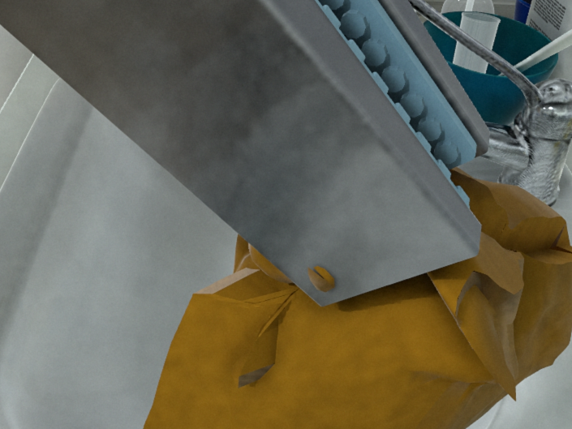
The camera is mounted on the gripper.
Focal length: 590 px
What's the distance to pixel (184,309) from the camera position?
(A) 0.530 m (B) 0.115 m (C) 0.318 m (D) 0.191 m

(A) 0.530 m

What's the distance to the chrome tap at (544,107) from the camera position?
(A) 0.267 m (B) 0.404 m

(B) 0.404 m

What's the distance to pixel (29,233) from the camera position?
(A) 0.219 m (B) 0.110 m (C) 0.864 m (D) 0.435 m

(D) 0.435 m

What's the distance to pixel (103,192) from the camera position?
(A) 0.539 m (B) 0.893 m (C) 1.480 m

(A) 0.539 m

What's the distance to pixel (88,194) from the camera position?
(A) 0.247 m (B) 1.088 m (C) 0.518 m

(C) 0.518 m

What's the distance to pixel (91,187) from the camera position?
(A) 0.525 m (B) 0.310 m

(A) 0.525 m

